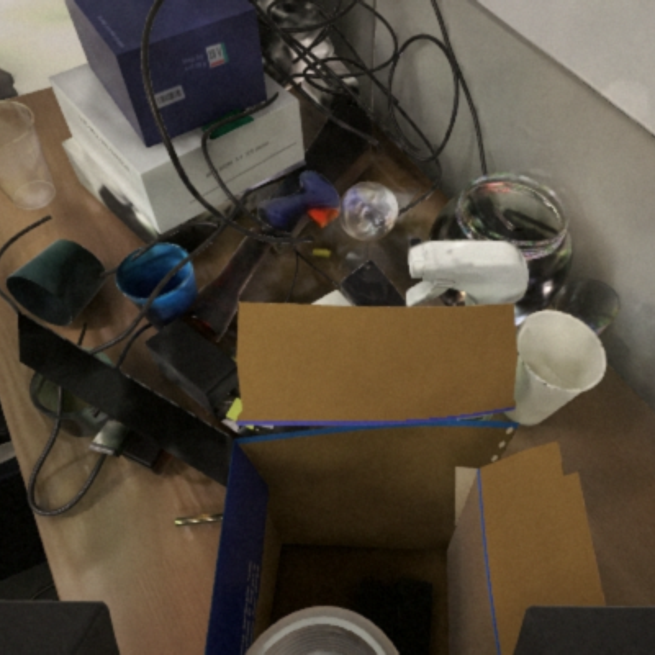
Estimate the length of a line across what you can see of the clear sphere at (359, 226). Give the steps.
True span ≈ 5.7 cm
Endpoints: (342, 226), (392, 226)
Span in pixels = 392 − 342 = 50 px
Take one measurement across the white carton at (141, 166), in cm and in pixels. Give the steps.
True span ≈ 24.6 cm
Endpoints: (57, 73), (189, 219)
Span in pixels = √((189 − 57)² + (219 − 73)²) = 197 px
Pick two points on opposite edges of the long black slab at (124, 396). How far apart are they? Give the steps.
True span ≈ 4.3 cm
Endpoints: (112, 417), (134, 379)
Span in pixels = √((134 − 112)² + (417 − 379)²) = 44 px
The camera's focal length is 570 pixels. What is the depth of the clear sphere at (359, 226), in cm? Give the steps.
Depth = focal length × true span / span in pixels = 570 × 5.7 / 50 = 65.0 cm
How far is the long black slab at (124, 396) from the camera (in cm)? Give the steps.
Depth = focal length × true span / span in pixels = 570 × 4.3 / 44 = 55.7 cm
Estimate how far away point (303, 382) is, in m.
0.357
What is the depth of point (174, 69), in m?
0.587
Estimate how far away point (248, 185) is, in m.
0.708
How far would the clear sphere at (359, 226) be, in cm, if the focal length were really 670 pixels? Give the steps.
Depth = focal length × true span / span in pixels = 670 × 5.7 / 50 = 76.4 cm
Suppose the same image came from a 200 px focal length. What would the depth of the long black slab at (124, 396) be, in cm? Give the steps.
Depth = focal length × true span / span in pixels = 200 × 4.3 / 44 = 19.5 cm
